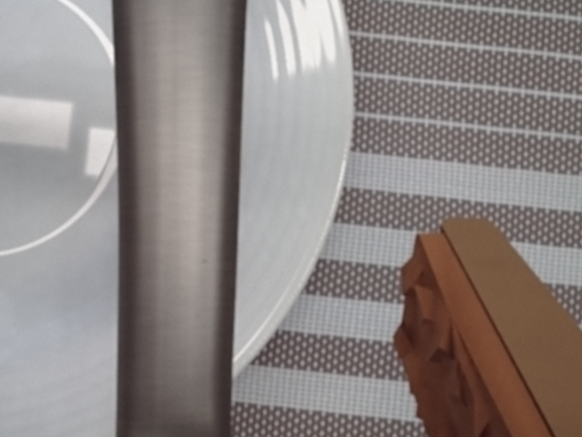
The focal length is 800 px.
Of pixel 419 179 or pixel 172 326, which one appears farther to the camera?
pixel 419 179

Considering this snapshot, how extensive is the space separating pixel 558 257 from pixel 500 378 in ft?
0.707

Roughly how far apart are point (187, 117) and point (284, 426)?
0.567 feet

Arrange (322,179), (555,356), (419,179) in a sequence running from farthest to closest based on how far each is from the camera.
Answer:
(419,179)
(322,179)
(555,356)

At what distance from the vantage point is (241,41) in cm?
8.6

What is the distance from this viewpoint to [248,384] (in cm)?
24.0

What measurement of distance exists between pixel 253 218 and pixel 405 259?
58 mm

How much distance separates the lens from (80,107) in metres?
0.235

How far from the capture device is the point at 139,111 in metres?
0.083

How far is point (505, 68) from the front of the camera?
0.852 ft

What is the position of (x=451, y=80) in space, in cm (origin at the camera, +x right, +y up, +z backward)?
(5.0, 4.3, -25.7)

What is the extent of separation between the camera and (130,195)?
0.269 ft

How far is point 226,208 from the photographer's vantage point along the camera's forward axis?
8.3 centimetres

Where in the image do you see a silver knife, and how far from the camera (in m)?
(186,197), 0.082 m

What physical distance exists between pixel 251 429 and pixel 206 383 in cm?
16.5

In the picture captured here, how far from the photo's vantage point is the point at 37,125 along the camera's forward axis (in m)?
0.233

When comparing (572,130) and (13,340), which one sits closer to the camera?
(13,340)

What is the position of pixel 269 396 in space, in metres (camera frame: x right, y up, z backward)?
(-0.007, -0.053, -0.240)
